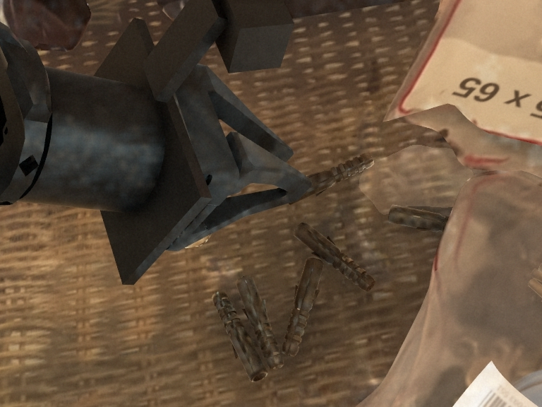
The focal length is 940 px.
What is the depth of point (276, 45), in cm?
36.2
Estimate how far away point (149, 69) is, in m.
0.387
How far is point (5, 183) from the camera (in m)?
0.363
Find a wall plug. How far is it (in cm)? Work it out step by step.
Position in the image: (311, 236)
Edge pixels: (295, 227), (374, 283)
Span in pixels = sqrt((374 - 295)^2 + (283 - 227)^2) = 97 px
True span ≈ 5.4 cm
Depth = focal length * true span / span in pixels = 940 * 5.4 / 97 = 52.3 cm
